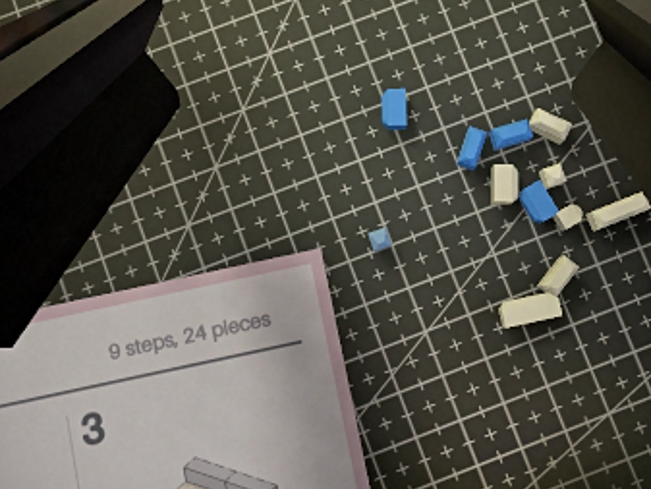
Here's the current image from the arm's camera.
distance from the spot at (x=607, y=203) to the white brick at (x=549, y=126)? Roughly is fine.

2 cm

Give me the depth of the white brick at (x=549, y=126). Roughly is fine.

15 cm

Give the 3D distance separating the spot at (x=296, y=194) and the blue brick at (x=537, y=201). Roughly is fine.

5 cm

Say the depth of the blue brick at (x=537, y=201). Roughly is fine.

15 cm

